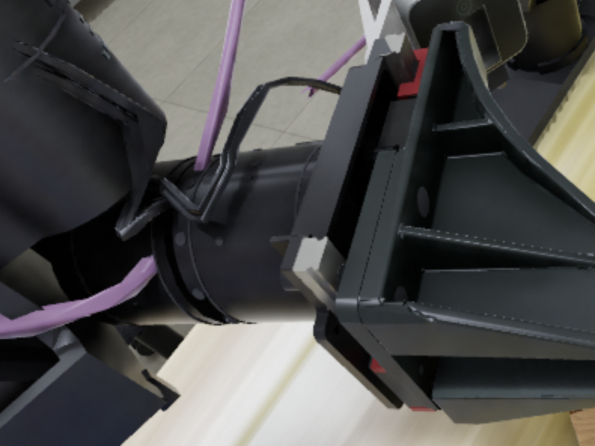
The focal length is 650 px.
From where the picture was taken, the spot at pixel column 457, row 128 is about 0.173 m away.
The depth of the spot at pixel column 149, row 243 minus the depth of the spot at pixel column 402, row 336 comes out to 0.069 m.
The distance between the lens and the spot at pixel column 428, row 268 is 0.162 m.
As the crow flies, the spot at pixel column 457, row 128 to the spot at pixel column 410, row 320 is 0.061 m.
The estimated depth of the spot at pixel column 410, row 320 from the camera is 0.139 m.
